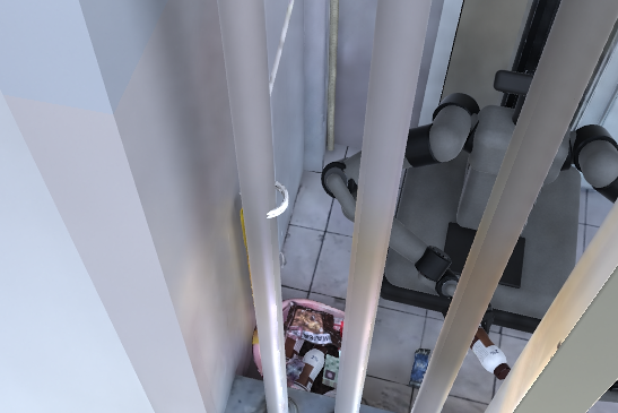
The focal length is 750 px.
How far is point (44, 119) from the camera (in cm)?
83.4
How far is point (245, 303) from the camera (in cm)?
177.6
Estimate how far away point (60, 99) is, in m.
0.796
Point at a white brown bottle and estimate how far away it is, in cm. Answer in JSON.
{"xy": [485, 349], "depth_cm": 173.9}
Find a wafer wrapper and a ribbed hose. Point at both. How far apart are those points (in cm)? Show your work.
Wafer wrapper: at (302, 319), depth ≈ 198.8 cm
Ribbed hose: at (333, 67), depth ≈ 207.2 cm
Offset across the image ≈ 68.2 cm
Depth offset = 207.2 - 198.8 = 8.4 cm
Distance = √(offset across the image² + depth offset²) = √(68.2² + 8.4²) = 68.7 cm
